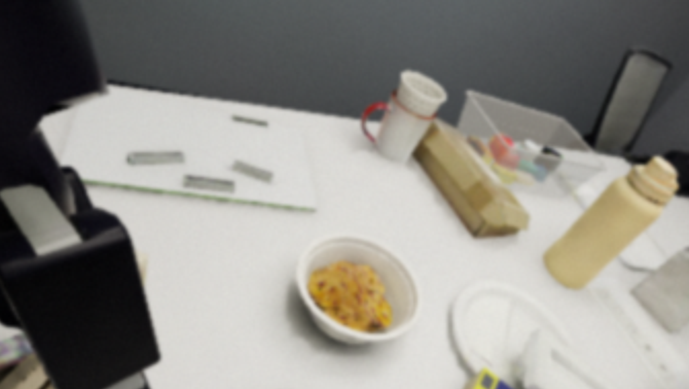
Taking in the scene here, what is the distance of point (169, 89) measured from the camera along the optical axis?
1.975m

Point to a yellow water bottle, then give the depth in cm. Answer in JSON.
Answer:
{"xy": [568, 256], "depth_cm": 71.6}

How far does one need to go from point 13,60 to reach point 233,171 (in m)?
0.525

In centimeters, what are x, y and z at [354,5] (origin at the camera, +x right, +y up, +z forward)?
(7.1, 77.0, 193.5)

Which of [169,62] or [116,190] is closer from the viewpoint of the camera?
[116,190]

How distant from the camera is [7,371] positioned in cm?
27.4

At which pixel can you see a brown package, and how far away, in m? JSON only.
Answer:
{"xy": [455, 175], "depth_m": 0.764}

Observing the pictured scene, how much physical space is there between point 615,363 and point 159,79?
1.868 metres

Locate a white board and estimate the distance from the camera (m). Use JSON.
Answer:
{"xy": [188, 128], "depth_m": 0.694}

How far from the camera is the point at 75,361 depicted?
132 millimetres

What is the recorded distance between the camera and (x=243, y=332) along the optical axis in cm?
48.1

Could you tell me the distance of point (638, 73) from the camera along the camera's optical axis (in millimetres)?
1568

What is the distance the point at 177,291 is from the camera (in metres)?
0.496

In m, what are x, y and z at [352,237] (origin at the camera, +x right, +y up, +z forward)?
(0.017, -0.057, 0.559)

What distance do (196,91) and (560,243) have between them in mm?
1678

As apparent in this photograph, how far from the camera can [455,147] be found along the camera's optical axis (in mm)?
799

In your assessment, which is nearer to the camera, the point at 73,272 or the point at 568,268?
the point at 73,272

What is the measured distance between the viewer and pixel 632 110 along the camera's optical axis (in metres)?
1.674

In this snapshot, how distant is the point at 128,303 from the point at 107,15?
1.864m
